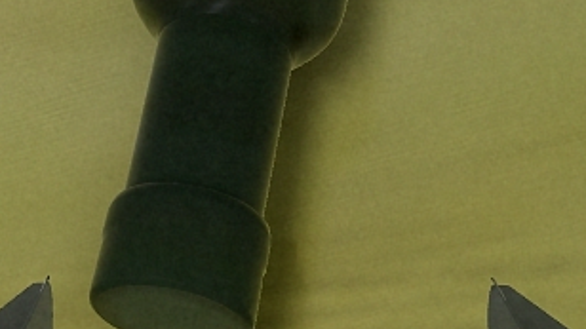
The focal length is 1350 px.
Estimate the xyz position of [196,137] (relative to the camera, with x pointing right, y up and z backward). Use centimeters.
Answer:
(-1.8, 0.5, -25.5)

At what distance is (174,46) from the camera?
0.881 feet

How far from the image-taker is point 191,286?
23.9 centimetres

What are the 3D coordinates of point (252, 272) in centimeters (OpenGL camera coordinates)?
(-0.8, -2.0, -24.9)

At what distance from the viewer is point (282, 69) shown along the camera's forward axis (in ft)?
0.895

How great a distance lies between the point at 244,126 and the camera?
0.852ft

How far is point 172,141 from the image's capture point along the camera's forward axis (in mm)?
256

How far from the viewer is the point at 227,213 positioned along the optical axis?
0.248 meters

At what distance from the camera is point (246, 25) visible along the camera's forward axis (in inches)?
10.57

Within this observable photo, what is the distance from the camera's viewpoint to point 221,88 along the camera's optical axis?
0.856ft

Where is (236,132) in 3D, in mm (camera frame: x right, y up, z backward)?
(-11, 6, -258)

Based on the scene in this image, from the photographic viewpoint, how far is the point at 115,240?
248 mm
